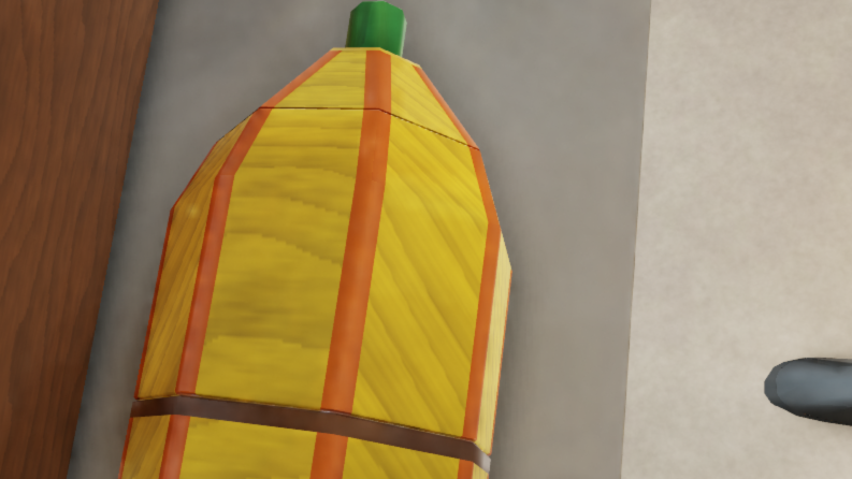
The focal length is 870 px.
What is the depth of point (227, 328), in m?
0.101
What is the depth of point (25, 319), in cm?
13.7
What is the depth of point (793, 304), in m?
0.828
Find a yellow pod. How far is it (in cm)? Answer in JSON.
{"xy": [274, 258], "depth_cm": 10.1}
